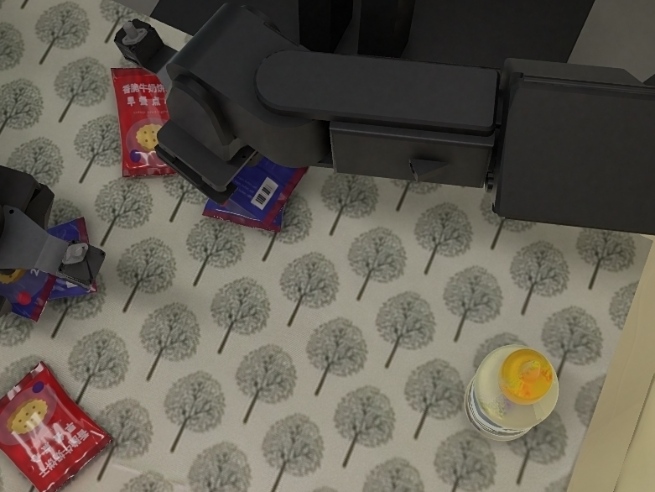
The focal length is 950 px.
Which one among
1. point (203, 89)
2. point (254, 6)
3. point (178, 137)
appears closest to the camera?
point (203, 89)

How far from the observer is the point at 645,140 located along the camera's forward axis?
0.53m

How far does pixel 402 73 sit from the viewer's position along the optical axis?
0.58m

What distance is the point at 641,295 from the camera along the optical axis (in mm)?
1023

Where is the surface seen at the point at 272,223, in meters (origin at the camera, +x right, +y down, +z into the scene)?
(-0.048, -0.019, 0.827)

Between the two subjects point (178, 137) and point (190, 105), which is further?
point (178, 137)

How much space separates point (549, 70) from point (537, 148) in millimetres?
57

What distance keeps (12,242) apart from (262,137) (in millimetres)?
194

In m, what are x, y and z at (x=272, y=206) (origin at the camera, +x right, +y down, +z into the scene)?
(-0.046, -0.034, 0.797)

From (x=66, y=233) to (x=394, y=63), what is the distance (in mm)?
371

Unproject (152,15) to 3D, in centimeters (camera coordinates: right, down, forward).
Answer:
(-26.8, -35.2, 144.9)

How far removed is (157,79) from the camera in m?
0.86

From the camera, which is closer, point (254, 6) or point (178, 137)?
point (178, 137)

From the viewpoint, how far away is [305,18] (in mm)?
1346

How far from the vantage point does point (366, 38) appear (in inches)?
51.89

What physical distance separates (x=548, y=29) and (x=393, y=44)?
0.28m

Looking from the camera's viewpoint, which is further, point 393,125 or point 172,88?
point 172,88

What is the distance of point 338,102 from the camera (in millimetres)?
573

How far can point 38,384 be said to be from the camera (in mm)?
780

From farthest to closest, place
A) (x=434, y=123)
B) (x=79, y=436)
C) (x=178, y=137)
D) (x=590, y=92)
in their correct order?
(x=79, y=436) → (x=178, y=137) → (x=434, y=123) → (x=590, y=92)

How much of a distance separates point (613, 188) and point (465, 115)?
96 mm

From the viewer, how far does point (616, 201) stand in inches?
21.50

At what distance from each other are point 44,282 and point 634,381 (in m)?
0.56
